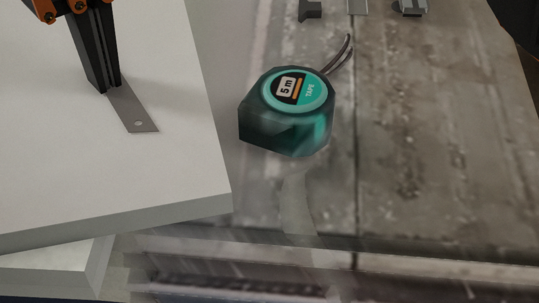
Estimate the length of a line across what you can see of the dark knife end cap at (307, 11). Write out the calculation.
Actual size: about 2.2 cm
Edge pixels: (298, 11), (321, 11)
Size in the image = 321 - 298 = 23 px
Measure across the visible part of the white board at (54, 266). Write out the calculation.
Actual size: about 2.4 cm
Edge pixels: (50, 246), (58, 286)
Size in the image = sqrt((58 - 50)^2 + (286 - 246)^2) = 41 px
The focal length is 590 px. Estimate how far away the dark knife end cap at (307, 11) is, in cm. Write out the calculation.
Distance from the camera = focal length * actual size / size in the image = 590 * 2.2 / 23 = 56.4 cm
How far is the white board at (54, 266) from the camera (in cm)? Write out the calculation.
Distance from the camera = focal length * actual size / size in the image = 590 * 2.4 / 41 = 34.5 cm
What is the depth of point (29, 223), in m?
0.33
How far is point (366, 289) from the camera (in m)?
0.39
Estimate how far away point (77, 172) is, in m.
0.35
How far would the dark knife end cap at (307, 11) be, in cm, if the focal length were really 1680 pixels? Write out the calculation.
Distance from the camera = focal length * actual size / size in the image = 1680 * 2.2 / 23 = 160.7 cm
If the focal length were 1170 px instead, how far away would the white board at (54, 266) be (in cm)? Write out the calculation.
Distance from the camera = focal length * actual size / size in the image = 1170 * 2.4 / 41 = 68.5 cm
